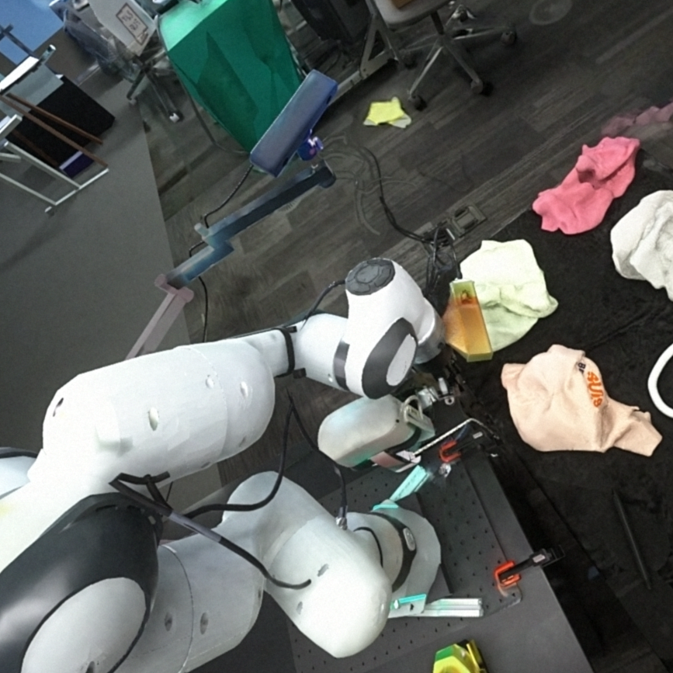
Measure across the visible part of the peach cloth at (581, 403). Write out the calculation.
True size ≈ 17.0 cm
Endpoints: (579, 450), (584, 351)
Size in the image = √((584 - 579)² + (450 - 351)²) = 99 px
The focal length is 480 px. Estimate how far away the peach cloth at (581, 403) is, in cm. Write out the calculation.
Depth = focal length × true size / size in the image = 480 × 17.0 / 99 = 82.4 cm
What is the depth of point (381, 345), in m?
0.604
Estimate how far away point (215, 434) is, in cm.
39.8
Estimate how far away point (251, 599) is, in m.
0.463
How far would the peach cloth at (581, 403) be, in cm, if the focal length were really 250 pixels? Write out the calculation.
Depth = focal length × true size / size in the image = 250 × 17.0 / 99 = 42.9 cm
